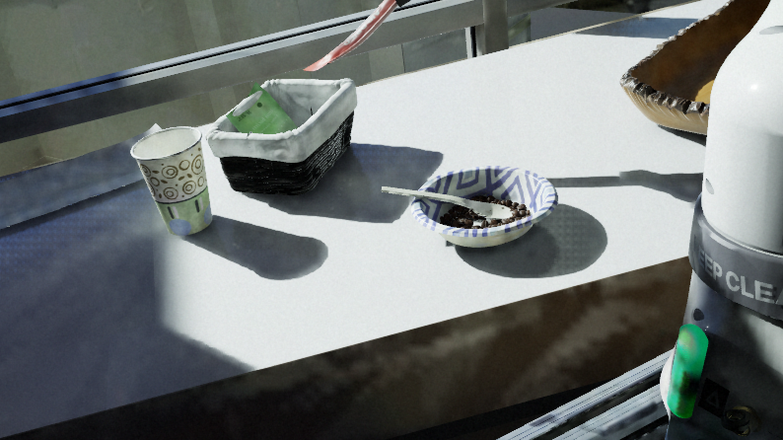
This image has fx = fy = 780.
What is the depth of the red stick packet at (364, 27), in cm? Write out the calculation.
Actual size ≈ 12.5 cm
Endpoints: (317, 69), (395, 1)
Size in the image = √((395 - 317)² + (69 - 1)²) = 103 px
Depth = focal length · actual size / size in the image = 780 · 12.5 / 103 = 94.7 cm
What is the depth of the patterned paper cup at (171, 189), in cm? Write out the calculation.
Actual size ≈ 13.4 cm
Endpoints: (164, 129), (178, 235)
Size in the image = √((178 - 164)² + (235 - 129)²) = 107 px
Depth = focal length · actual size / size in the image = 780 · 13.4 / 107 = 97.7 cm
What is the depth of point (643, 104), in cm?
93.6
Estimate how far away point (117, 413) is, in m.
0.723
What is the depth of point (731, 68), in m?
0.416
